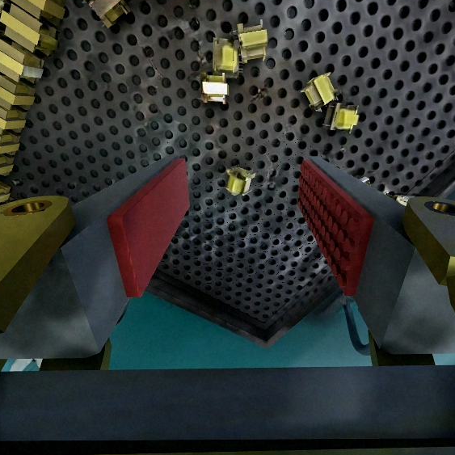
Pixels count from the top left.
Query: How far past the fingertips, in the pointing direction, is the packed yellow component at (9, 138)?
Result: 56 mm
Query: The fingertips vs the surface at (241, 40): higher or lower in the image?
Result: lower
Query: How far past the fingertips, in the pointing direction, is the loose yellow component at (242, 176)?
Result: 43 mm
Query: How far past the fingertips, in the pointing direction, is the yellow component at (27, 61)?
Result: 53 mm
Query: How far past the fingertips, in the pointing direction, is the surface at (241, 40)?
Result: 43 mm
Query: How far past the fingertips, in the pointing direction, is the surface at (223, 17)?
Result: 61 mm
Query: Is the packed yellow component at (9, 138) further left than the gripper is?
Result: yep
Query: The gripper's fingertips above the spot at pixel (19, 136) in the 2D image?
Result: nope
